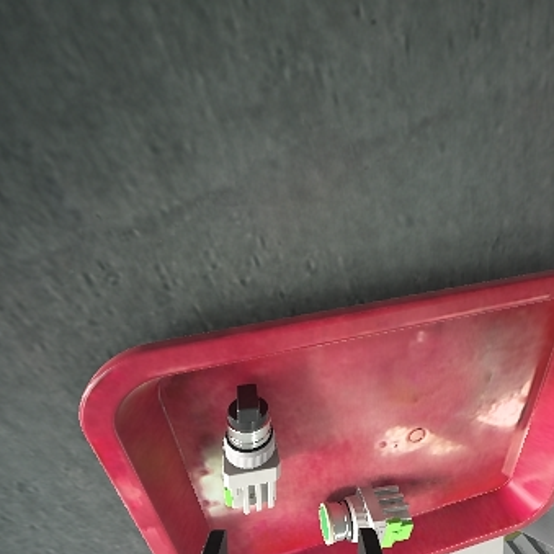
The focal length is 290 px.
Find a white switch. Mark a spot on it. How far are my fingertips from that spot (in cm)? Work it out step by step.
Where the fingertips would meet: pixel (292, 541), depth: about 11.8 cm
White switch: pixel (244, 422), depth: about 14.7 cm
Forward = object depth - fingertip depth = 14.7 - 11.8 = 2.9 cm
Right of the fingertips: about -2.5 cm
Down from the fingertips: about -3.7 cm
Straight-line distance = sqrt(forward^2 + right^2 + down^2) = sqrt(2.9^2 + (-2.5)^2 + (-3.7)^2) = 5.3 cm
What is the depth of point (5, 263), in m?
0.12
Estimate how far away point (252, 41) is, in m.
0.11
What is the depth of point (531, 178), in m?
0.16
